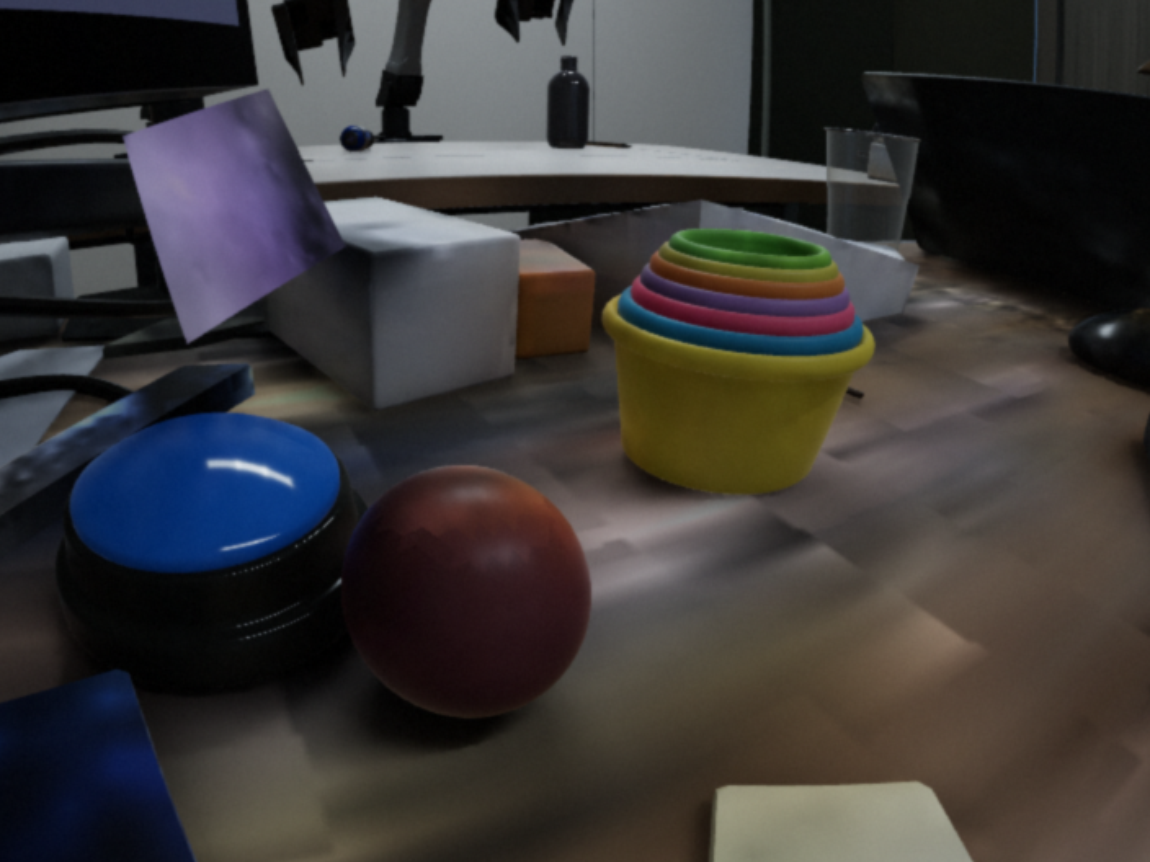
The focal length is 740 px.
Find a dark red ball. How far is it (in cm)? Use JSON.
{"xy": [438, 585], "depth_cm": 11.0}
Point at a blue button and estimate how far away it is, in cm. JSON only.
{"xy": [254, 518], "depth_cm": 13.9}
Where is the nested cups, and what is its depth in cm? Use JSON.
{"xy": [701, 364], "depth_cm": 19.0}
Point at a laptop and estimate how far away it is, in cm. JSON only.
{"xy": [997, 167], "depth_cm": 51.6}
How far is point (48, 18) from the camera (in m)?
0.12
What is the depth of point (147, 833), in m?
0.08
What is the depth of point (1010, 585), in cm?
15.7
